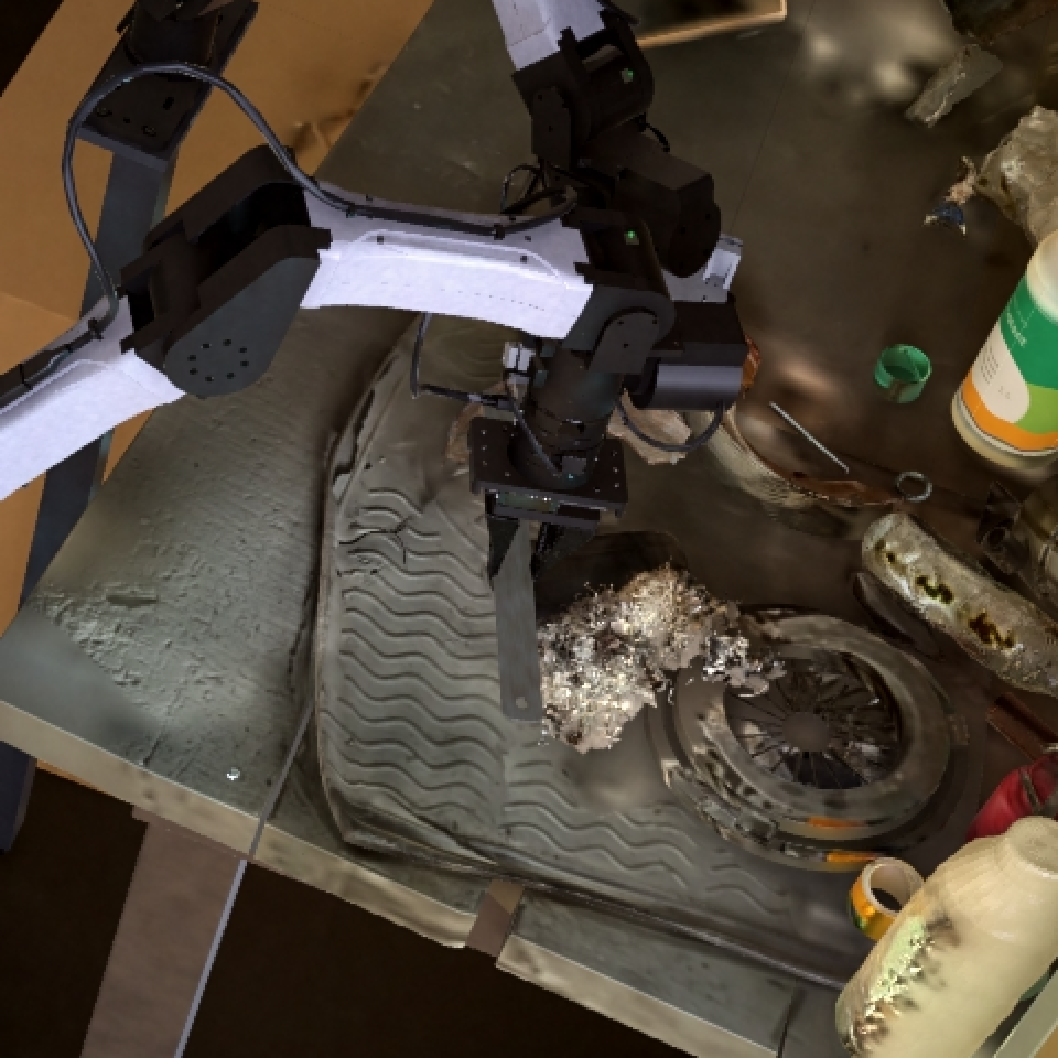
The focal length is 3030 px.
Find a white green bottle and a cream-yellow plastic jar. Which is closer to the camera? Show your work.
White green bottle: at (1043, 408), depth ≈ 231.7 cm
Cream-yellow plastic jar: at (984, 942), depth ≈ 182.7 cm
Depths: 182.7 < 231.7
Closer to the camera: cream-yellow plastic jar
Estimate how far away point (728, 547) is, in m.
2.229
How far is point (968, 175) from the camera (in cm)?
258.2
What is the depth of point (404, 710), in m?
2.047
